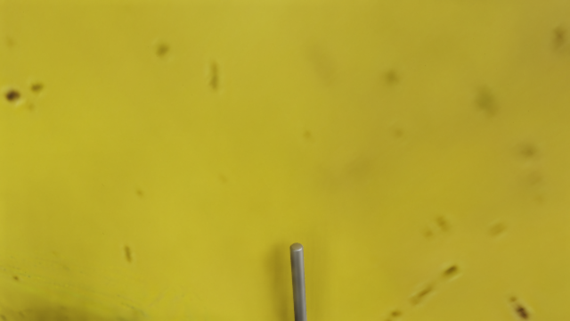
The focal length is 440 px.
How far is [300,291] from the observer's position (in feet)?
0.328

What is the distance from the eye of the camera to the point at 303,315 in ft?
0.340

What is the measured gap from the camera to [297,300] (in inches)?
3.99

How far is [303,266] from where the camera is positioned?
0.319ft

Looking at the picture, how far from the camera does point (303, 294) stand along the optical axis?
0.101 m

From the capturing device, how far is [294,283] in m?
0.099

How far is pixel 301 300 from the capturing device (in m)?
0.101

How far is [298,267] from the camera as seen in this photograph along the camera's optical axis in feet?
0.317

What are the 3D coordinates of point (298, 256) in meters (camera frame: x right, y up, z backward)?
(0.003, -0.021, -0.095)

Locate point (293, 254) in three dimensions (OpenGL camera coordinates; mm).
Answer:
(2, -20, -95)
